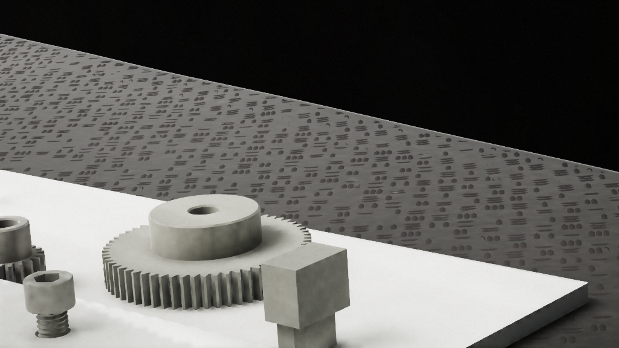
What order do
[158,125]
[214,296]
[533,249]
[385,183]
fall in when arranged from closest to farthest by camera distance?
1. [214,296]
2. [533,249]
3. [385,183]
4. [158,125]

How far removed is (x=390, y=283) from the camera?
55.3cm

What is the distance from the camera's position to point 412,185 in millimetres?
671

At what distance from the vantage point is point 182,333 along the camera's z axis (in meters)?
0.484

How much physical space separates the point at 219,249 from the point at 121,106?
278 mm

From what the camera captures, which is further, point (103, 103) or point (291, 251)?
point (103, 103)

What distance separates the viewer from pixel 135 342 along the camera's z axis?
0.480m

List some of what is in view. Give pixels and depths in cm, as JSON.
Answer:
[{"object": "gray rectangular block", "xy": [307, 272], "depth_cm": 49.0}, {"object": "large gray gear", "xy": [210, 234], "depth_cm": 55.1}, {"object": "small gray cylinder", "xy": [52, 296], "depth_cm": 48.3}]

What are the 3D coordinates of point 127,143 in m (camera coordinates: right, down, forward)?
(-0.073, -0.012, 0.757)

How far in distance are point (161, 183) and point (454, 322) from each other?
0.205 m

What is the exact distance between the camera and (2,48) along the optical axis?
37.68 inches

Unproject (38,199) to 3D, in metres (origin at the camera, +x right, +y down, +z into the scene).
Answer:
(-0.095, 0.009, 0.663)

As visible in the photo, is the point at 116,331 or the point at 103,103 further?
the point at 103,103

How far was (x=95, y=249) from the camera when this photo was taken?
23.73 inches

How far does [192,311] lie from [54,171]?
0.198m

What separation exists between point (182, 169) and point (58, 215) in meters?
0.082

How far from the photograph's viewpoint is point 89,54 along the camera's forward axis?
0.925 m

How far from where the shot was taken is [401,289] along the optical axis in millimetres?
548
